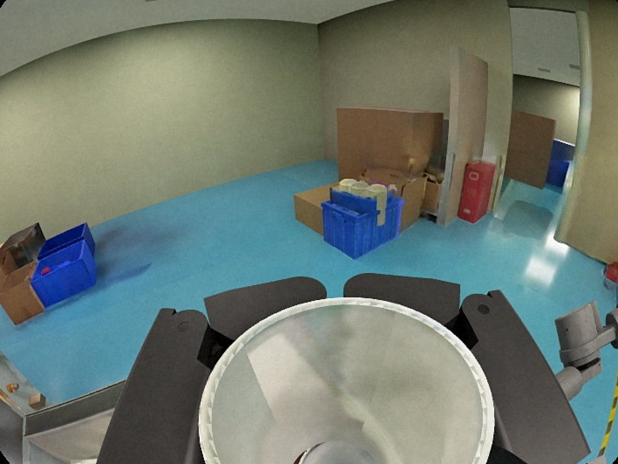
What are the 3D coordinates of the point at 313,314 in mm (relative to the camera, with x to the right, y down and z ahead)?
(2, 30, 93)

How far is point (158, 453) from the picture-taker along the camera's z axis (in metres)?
0.049

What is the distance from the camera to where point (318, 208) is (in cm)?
194.9

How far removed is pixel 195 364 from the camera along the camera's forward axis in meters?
0.080

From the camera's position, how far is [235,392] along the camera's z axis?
0.247 ft

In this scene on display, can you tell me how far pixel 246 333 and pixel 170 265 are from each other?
1988 mm

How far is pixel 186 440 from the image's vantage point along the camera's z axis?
0.054 m

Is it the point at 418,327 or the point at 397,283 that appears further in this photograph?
the point at 397,283

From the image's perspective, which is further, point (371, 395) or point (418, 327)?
point (371, 395)

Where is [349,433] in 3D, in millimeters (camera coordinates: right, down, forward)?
(31, 160, 164)

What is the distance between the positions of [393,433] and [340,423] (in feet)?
0.155

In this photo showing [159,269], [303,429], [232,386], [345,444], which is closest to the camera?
[232,386]

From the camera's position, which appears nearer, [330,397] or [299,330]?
[299,330]

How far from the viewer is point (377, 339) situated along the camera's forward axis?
0.098 metres

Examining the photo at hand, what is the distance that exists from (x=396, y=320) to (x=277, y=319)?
0.043 metres

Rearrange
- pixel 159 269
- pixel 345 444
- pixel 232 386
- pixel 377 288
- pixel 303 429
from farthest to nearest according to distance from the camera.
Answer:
pixel 159 269 > pixel 345 444 > pixel 303 429 > pixel 377 288 > pixel 232 386

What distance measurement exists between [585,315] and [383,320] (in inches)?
14.79

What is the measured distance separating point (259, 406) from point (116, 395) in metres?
0.348

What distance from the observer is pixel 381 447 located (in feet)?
0.463

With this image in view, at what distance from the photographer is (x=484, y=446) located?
3.9cm

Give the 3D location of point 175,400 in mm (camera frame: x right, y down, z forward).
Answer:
(-44, 55, 66)

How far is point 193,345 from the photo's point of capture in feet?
0.287

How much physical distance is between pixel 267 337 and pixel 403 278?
0.070 meters
